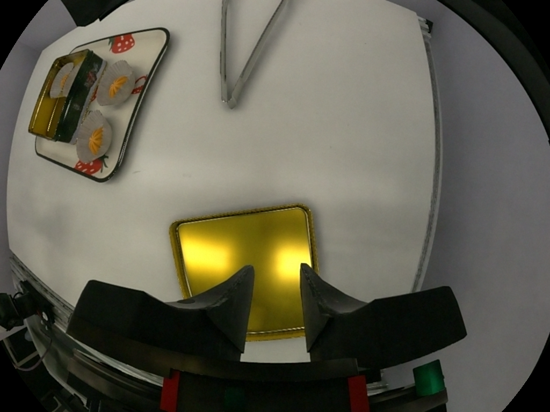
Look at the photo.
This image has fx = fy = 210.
What's the spacing between the jaw tips and the rectangular cookie tin at (67, 120)? Report lengths in inches. Tell me briefly.
Answer: Estimated at 15.7 in.
Under 20 in from my fingertips to the white paper cup at (89, 125)? True or false?
Answer: true
Point (153, 52) right of the gripper? True or false?
Answer: false
Should the end effector go left or right so it's aligned with point (492, 212)? Tell me briefly.
Answer: Should be right.
fingertips to point (273, 299) under 3 in? True or false?
Answer: false
